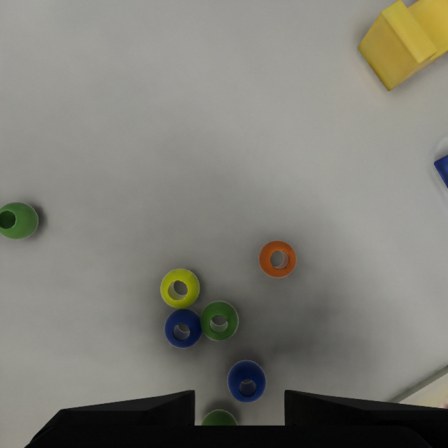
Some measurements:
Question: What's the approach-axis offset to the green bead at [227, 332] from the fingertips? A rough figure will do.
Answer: About 2 cm.

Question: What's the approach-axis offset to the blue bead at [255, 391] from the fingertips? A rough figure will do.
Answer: About 2 cm.

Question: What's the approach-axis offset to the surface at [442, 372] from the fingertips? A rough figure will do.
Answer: About 3 cm.

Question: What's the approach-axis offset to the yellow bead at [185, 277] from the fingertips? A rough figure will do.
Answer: About 2 cm.

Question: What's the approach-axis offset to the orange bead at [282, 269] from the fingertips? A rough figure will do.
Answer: About 2 cm.

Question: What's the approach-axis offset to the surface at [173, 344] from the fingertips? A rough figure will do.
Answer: About 2 cm.

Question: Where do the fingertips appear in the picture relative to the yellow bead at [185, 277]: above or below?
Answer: Below.

